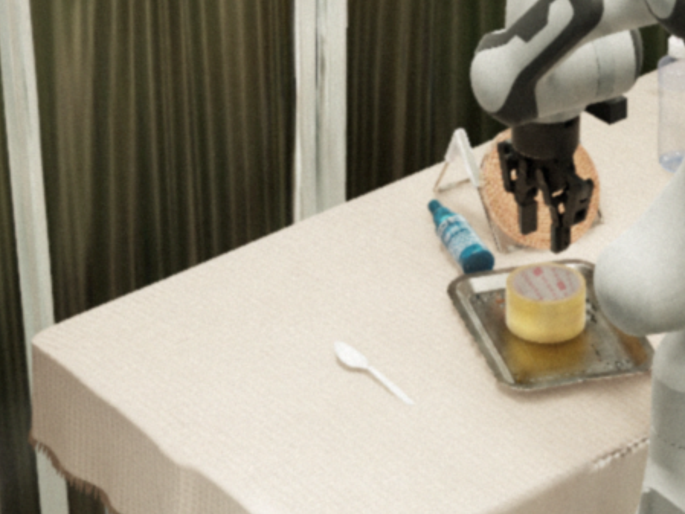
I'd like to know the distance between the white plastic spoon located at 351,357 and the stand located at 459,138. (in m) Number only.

0.35

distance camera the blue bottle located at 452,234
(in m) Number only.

3.93

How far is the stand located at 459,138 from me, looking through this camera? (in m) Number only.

3.96

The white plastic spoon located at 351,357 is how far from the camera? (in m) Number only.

3.76

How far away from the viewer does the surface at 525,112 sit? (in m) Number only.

3.40

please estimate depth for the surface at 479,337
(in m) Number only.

3.77

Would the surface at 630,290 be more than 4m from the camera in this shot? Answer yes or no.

no

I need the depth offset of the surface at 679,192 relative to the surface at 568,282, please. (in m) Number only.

-0.65

